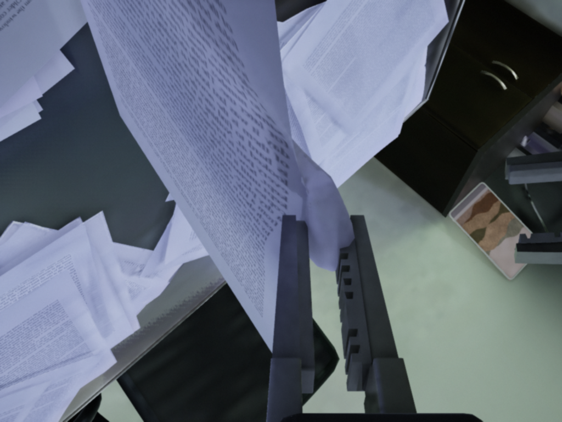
What's the camera depth reading for point (x=72, y=321) (centimetres)?
The camera is 57.8 cm from point (x=72, y=321).
Point (x=241, y=379): how much farther than point (x=163, y=89) (centimetres)?
That's about 101.6 cm.
If I'm looking through this camera, how far away is the white printed sheet at pixel (x=9, y=130) (centimetres)?
I'd estimate 35.1 cm.
Distance to point (x=34, y=309) exceeds distance to point (x=184, y=62) by how much (centimetres)?
34.9 cm farther.
Using depth, how far is the white printed sheet at pixel (x=9, y=130) from point (x=241, y=379) (centimetres)?
Roughly 98.8 cm.
How much farther into the scene does point (x=479, y=104) lie than point (x=37, y=285) (centimetres)?
Just about 129.1 cm.
